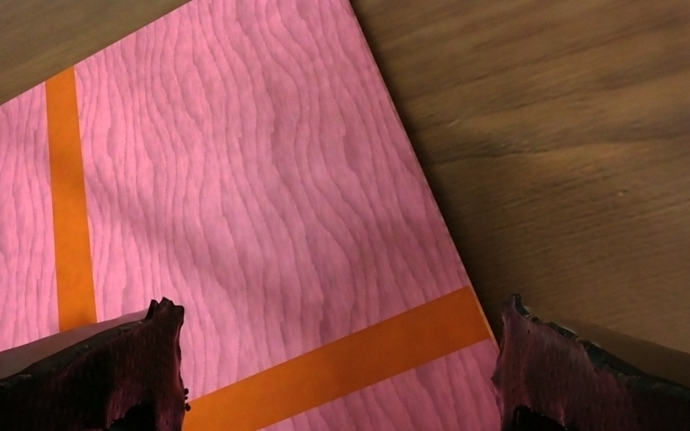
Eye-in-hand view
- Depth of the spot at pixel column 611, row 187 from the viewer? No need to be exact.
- approximately 17 centimeters
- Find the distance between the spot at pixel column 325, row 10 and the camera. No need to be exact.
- approximately 21 centimeters
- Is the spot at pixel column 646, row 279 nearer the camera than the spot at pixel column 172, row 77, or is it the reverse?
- the spot at pixel column 646, row 279
